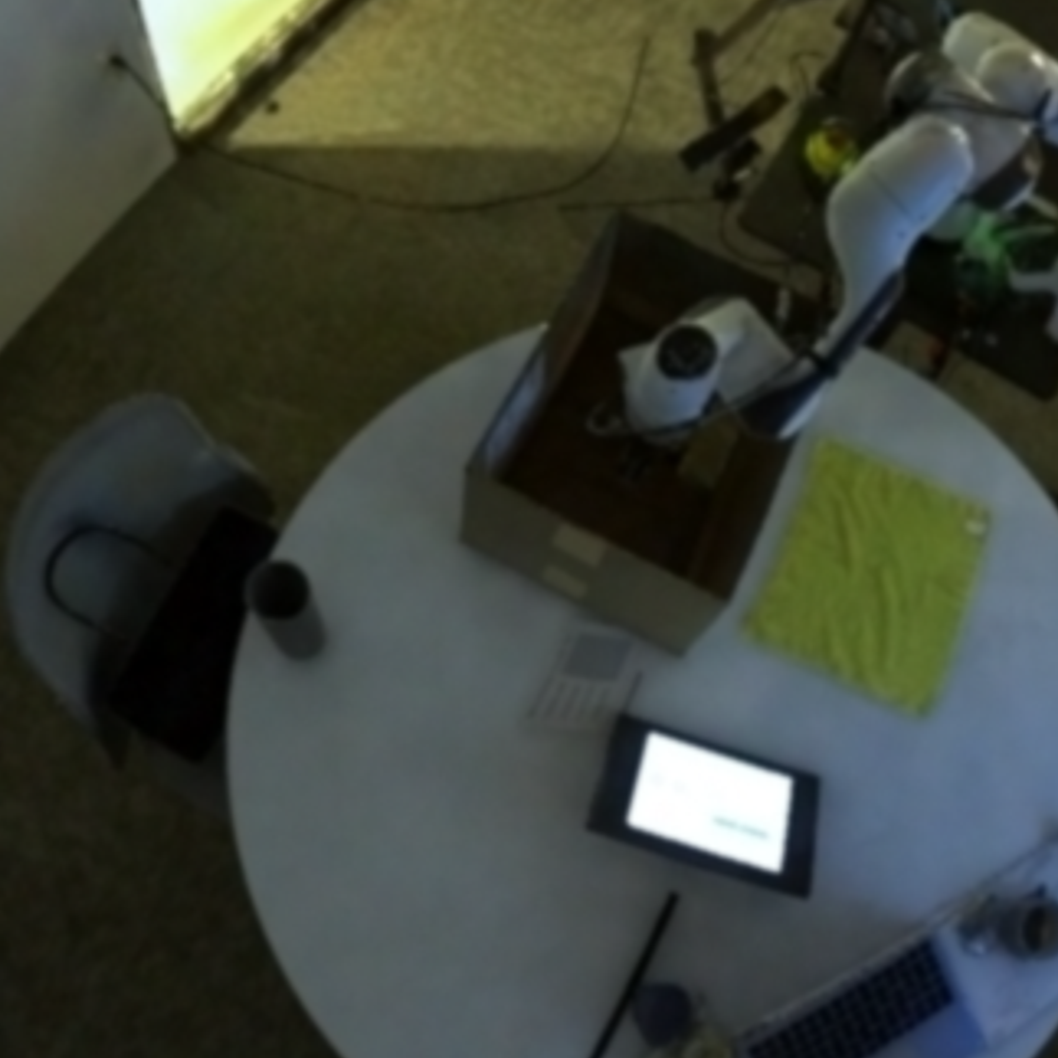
Could you tell me whether the printed paper located at 601,679 would fit into a gap 0.3m wide? True or false?
True

What's the range from the camera to the printed paper located at 601,679? Use a full sentence.
The printed paper located at 601,679 has a depth from the camera of 1.42m.

Find the distance between the black tablet located at 643,777 and the camera. Use a full sentence.
The black tablet located at 643,777 is at a depth of 1.31m.

From the camera, how far is the yellow-green towel located at 889,610? Use a full sentence.
The image puts the yellow-green towel located at 889,610 at a depth of 1.48m.

